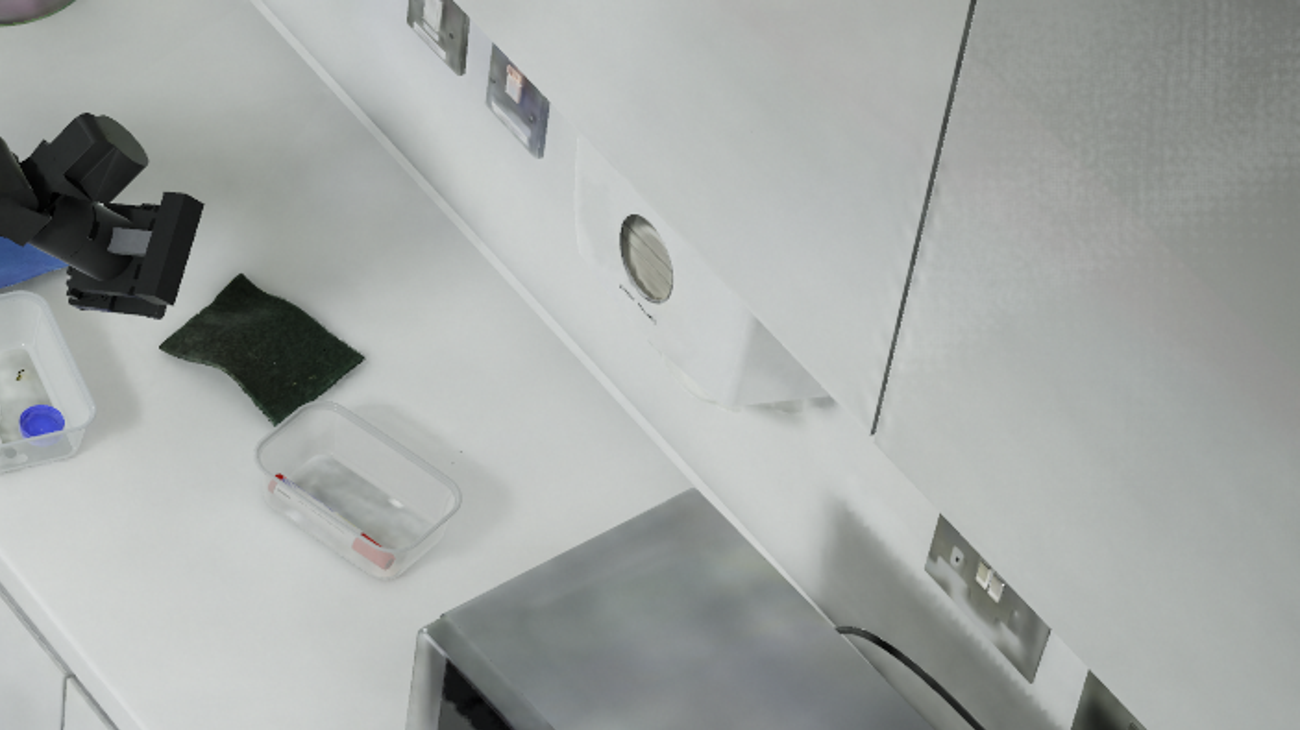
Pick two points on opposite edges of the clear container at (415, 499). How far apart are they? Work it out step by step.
True span ~ 17.6 cm
Edges: (270, 432), (436, 543)
Span in the image = sqrt((436 - 270)**2 + (543 - 432)**2) = 200 px
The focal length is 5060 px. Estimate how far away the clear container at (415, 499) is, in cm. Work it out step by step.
Depth = focal length * true span / span in the image = 5060 * 17.6 / 200 = 445.3 cm
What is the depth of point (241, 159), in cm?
467.5
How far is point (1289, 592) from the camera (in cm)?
329.0
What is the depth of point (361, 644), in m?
4.334
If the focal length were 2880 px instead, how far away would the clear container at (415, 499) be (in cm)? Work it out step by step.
Depth = focal length * true span / span in the image = 2880 * 17.6 / 200 = 253.4 cm
